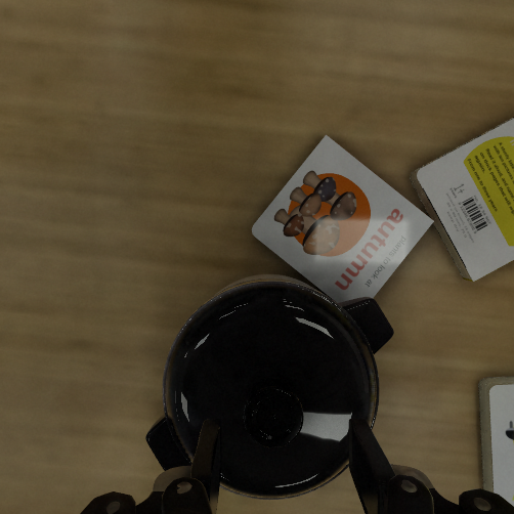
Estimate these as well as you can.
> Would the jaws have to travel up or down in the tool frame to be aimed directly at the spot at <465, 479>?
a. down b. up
a
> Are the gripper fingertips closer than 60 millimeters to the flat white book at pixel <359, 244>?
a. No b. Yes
a
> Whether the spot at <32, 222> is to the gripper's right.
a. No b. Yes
a
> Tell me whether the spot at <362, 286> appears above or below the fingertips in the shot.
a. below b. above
b
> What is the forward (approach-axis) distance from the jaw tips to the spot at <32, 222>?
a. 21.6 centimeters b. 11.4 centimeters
b
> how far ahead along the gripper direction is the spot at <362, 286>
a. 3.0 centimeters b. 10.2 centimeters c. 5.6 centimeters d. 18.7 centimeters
b
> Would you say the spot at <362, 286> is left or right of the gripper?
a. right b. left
a
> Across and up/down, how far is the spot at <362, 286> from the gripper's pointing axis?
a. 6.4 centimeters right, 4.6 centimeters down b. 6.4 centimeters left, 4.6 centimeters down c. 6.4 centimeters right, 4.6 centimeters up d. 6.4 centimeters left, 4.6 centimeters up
c
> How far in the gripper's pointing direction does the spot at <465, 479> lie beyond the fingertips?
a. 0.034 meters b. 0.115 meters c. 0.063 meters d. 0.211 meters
b
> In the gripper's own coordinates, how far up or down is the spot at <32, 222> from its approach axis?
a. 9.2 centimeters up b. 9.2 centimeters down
a
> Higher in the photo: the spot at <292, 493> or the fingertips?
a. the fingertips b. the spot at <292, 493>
a
